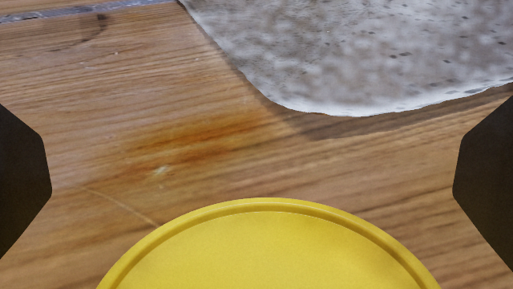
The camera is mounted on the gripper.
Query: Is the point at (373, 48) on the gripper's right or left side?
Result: right
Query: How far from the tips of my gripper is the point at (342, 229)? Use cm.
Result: 3.6 centimeters
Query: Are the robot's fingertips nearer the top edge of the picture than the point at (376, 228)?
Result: yes
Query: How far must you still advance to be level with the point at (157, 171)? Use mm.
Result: 103 millimeters
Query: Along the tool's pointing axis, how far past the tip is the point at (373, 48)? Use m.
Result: 0.217 meters
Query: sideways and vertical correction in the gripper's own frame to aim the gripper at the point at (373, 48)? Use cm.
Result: 7.2 centimeters right, then 2.7 centimeters down
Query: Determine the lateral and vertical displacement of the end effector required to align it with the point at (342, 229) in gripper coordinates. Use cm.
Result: 2.0 centimeters right, then 2.4 centimeters down
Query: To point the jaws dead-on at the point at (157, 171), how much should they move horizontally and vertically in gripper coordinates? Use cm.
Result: 4.0 centimeters left, then 5.3 centimeters down
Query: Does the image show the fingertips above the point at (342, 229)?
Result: yes
